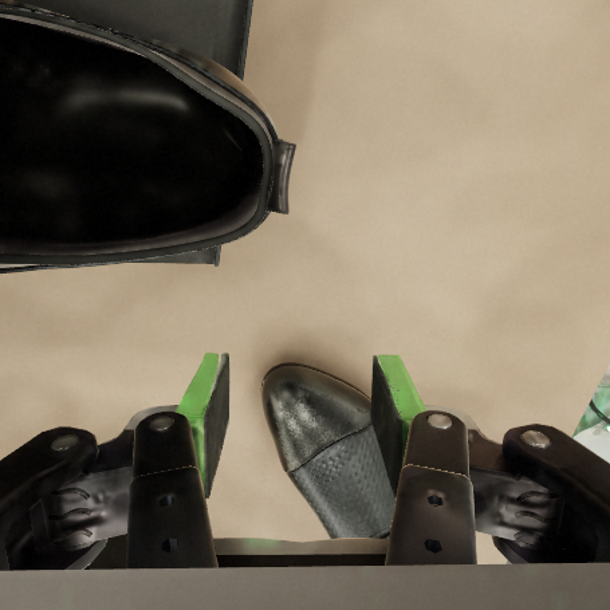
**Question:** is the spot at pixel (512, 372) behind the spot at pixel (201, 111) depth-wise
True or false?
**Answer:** true

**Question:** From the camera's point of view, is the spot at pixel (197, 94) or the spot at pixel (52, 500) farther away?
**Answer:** spot at pixel (197, 94)

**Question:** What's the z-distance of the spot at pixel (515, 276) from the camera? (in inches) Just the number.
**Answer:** 14.6

